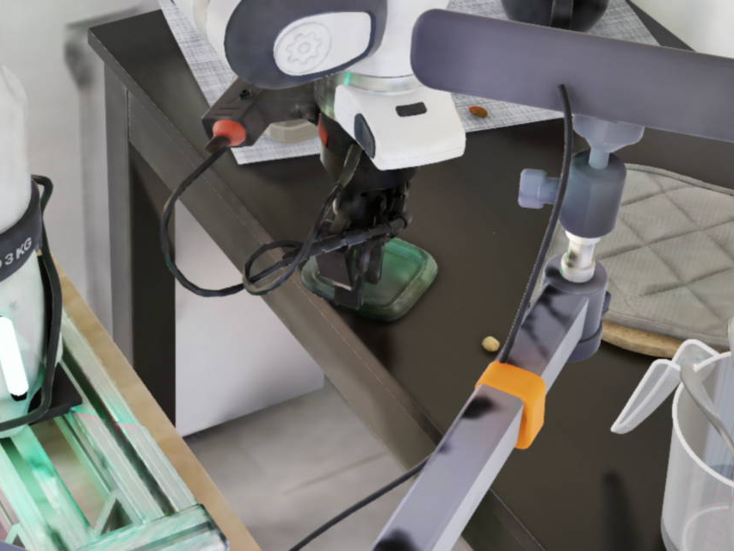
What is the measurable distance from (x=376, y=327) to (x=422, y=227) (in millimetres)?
132

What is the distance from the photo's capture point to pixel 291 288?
148.4 cm

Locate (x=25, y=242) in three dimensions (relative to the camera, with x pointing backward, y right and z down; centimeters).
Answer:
(-119.0, -22.6, -2.2)

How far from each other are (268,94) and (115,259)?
61.6 centimetres

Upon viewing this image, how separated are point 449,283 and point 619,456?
0.216 metres

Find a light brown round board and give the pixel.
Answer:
[639,338]

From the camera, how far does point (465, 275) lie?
1438mm

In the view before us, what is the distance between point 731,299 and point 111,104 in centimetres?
63.6

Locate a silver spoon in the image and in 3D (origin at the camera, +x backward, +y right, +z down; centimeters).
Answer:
[700, 400], at (-118.2, 21.9, 8.2)

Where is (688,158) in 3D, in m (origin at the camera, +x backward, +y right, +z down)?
(-1.581, 0.282, -0.102)

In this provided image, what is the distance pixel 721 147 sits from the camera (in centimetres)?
159.8

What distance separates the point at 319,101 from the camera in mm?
1254

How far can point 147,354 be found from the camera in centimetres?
189.2

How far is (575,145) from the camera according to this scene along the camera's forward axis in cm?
158.6

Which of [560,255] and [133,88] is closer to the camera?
[560,255]

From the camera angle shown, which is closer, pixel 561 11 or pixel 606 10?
pixel 561 11

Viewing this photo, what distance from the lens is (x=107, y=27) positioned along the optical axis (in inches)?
66.17

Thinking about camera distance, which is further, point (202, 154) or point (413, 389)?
point (202, 154)

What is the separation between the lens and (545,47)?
71.2cm
